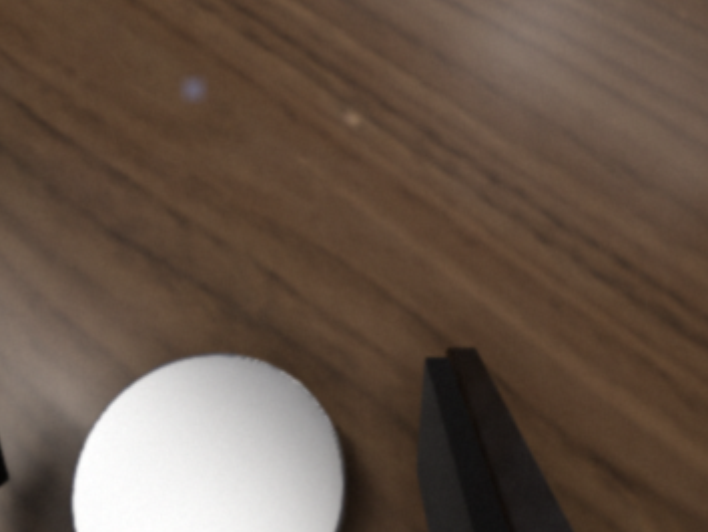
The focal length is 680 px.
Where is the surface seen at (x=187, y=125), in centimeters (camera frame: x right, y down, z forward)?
(-3.3, -2.8, 13.4)

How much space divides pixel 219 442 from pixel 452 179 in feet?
0.220

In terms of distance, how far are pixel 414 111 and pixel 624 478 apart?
0.077 meters

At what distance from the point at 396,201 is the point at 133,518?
0.071m

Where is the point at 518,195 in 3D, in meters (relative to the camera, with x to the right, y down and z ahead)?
(0.031, -0.013, 0.130)

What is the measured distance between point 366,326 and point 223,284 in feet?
0.085

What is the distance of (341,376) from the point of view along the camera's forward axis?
11.2cm

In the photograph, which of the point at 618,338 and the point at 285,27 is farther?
the point at 285,27

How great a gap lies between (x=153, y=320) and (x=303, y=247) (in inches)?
1.15

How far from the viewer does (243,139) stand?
0.133m

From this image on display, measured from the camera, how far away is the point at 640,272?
0.124m

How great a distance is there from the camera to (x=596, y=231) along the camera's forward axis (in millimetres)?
127

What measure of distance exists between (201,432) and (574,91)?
0.101 meters

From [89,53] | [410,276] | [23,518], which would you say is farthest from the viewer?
[89,53]

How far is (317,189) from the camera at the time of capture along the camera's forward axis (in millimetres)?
128

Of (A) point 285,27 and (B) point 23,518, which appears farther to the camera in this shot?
(A) point 285,27

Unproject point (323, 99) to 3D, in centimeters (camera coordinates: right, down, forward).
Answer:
(-0.6, -3.3, 13.8)

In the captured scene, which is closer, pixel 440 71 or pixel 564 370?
pixel 564 370

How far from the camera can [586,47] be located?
0.485ft

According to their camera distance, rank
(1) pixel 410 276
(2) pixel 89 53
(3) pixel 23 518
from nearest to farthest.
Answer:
1. (3) pixel 23 518
2. (1) pixel 410 276
3. (2) pixel 89 53

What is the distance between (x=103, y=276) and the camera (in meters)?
0.118

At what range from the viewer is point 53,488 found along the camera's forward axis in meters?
0.101

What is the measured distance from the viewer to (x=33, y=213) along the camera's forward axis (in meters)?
0.123
